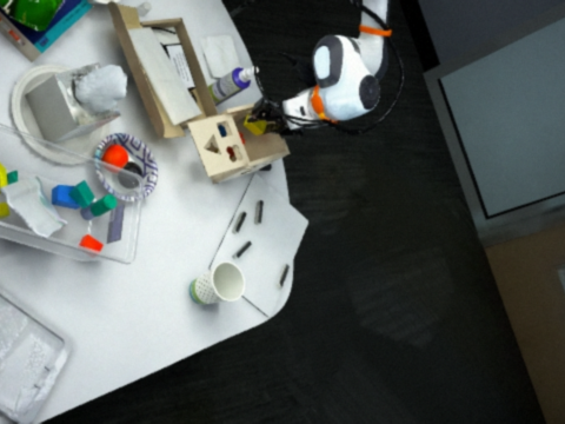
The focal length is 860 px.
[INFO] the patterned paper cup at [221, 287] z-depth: 1.9 metres
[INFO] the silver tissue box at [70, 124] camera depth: 1.7 metres
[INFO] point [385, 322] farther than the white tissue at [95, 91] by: 1.8 metres
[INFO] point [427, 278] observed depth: 3.7 metres
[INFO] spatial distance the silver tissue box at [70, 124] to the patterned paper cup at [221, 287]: 0.5 metres
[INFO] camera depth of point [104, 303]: 1.8 metres
